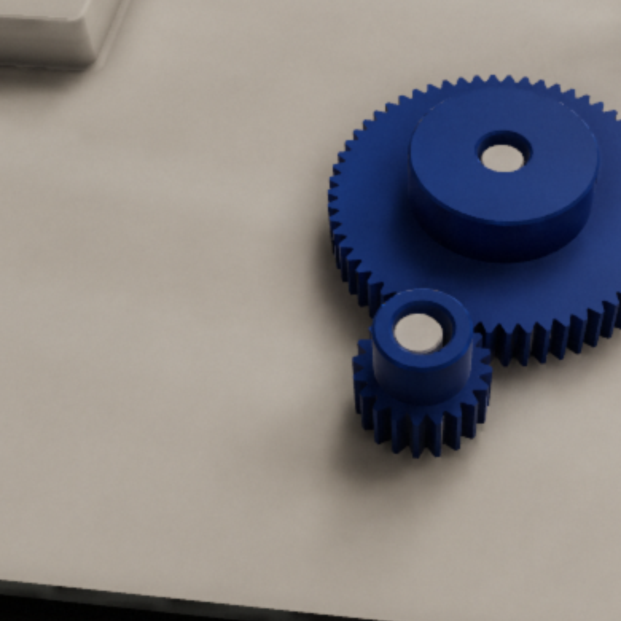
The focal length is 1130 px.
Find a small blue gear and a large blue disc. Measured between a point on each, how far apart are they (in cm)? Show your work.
Small blue gear: at (413, 382), depth: about 17.0 cm
Large blue disc: at (558, 228), depth: about 19.0 cm
Offset in the image plane: about 3.4 cm
Depth offset = 19.0 - 17.0 = 2.0 cm
Distance = sqrt(offset in the image plane^2 + depth offset^2) = sqrt(3.4^2 + 2.0^2) = 3.9 cm
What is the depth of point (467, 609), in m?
0.165
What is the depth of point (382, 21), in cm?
25.0
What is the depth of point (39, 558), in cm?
17.1
